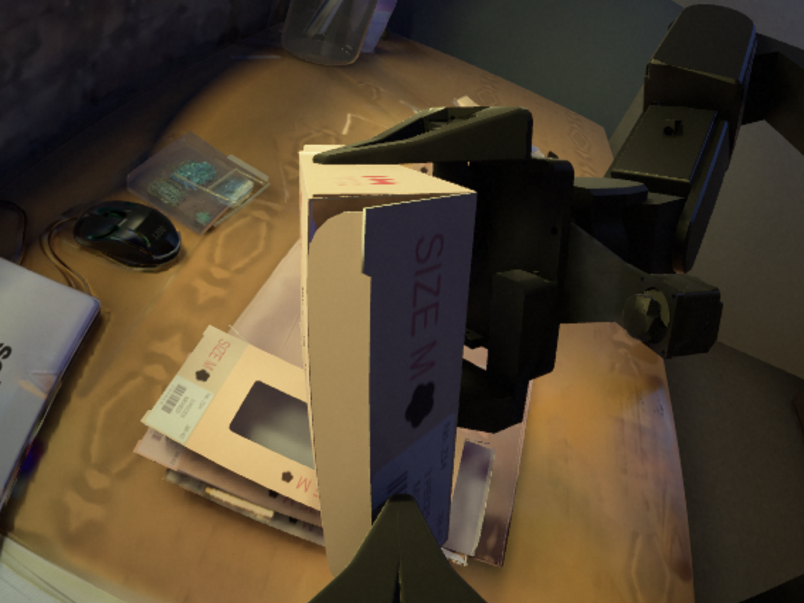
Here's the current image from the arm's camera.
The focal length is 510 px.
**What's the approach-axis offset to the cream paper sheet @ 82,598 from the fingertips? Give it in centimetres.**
Roughly 9.3 centimetres ahead of the tips.

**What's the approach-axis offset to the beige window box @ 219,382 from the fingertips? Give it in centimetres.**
Roughly 21.1 centimetres ahead of the tips.

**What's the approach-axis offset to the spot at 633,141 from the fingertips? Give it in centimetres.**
Roughly 28.6 centimetres ahead of the tips.

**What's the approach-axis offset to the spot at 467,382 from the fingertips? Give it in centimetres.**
Roughly 12.2 centimetres ahead of the tips.

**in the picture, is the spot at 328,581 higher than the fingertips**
No.

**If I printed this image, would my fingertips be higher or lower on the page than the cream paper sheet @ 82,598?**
In the image, the fingertips appear higher than the cream paper sheet @ 82,598.

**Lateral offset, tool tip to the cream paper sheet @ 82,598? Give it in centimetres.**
Should be 23.5 centimetres left.

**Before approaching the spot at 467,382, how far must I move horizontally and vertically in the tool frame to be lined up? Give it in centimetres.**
The gripper should go 2.7 centimetres right and 3.4 centimetres down.

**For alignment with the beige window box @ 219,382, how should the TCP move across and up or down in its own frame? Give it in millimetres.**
You'd move 134 millimetres left and 84 millimetres down.

